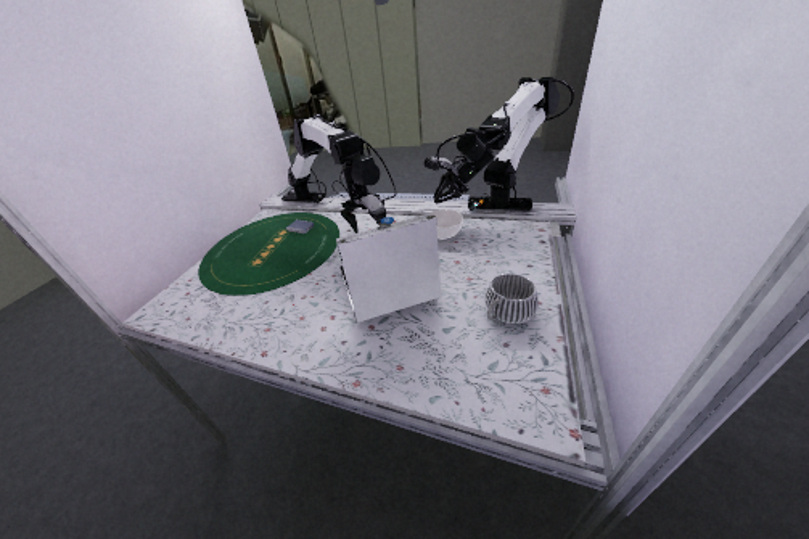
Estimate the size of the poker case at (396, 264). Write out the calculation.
Actual size: about 21.5 cm
Endpoints: (342, 281), (439, 252)
Apparent size = sqrt((439 - 342)^2 + (281 - 252)^2) = 101 px
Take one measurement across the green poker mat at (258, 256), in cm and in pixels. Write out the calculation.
Actual size: about 48.6 cm
Endpoints: (199, 277), (339, 230)
Apparent size = sqrt((339 - 199)^2 + (277 - 230)^2) = 148 px
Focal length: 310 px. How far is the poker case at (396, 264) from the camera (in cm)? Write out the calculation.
Depth = focal length * actual size / apparent size = 310 * 21.5 / 101 = 66.0 cm
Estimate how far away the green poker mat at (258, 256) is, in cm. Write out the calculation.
Depth = focal length * actual size / apparent size = 310 * 48.6 / 148 = 101.8 cm
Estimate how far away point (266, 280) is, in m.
0.945
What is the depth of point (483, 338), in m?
0.656
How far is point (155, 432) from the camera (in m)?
1.426
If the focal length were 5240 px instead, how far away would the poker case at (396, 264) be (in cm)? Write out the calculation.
Depth = focal length * actual size / apparent size = 5240 * 21.5 / 101 = 1115.4 cm
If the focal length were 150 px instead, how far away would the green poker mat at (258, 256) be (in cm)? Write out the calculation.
Depth = focal length * actual size / apparent size = 150 * 48.6 / 148 = 49.3 cm
